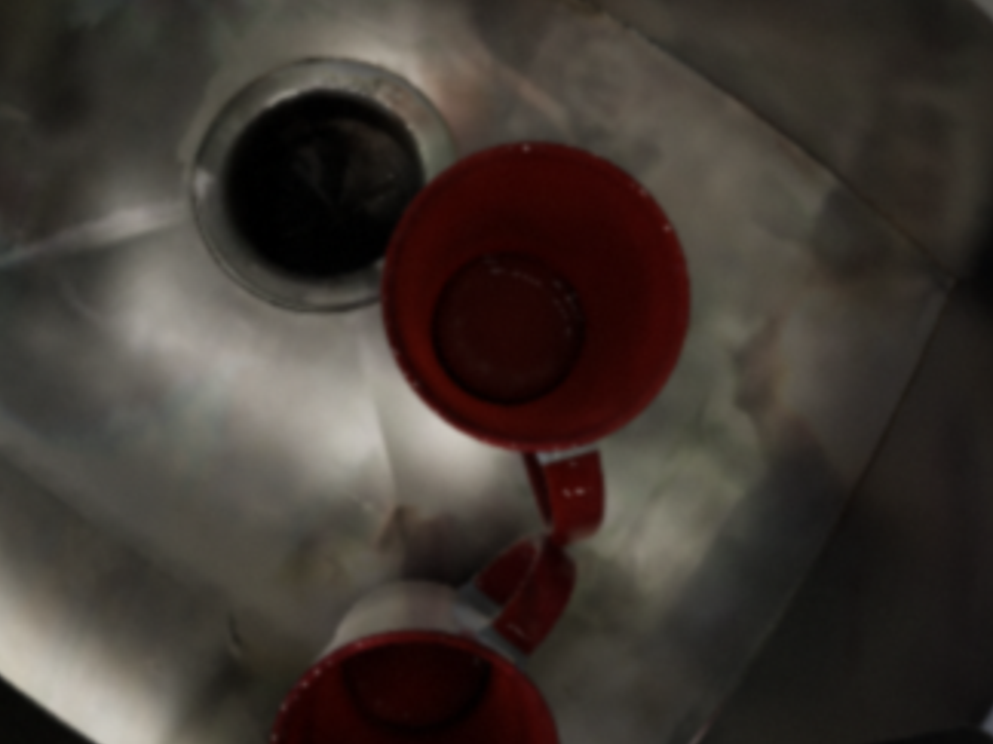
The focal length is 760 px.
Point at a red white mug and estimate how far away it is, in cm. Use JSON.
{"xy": [476, 313], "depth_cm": 31.2}
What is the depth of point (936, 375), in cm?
28.9
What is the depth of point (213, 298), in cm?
32.0
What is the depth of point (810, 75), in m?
0.248
